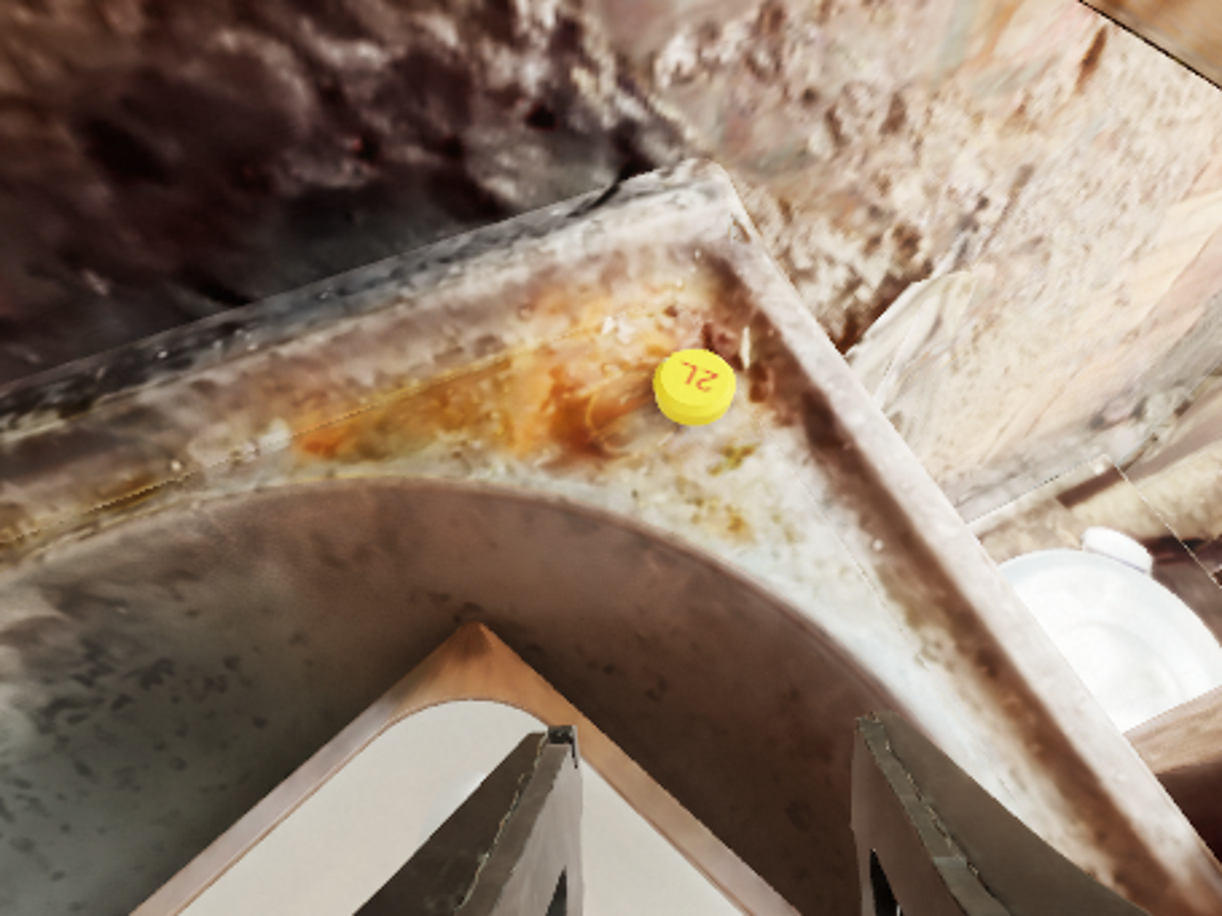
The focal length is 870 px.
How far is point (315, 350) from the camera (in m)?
0.31
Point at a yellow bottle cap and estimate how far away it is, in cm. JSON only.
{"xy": [688, 401], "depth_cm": 32.2}
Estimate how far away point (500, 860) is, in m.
0.07
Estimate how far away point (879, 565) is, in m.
0.30
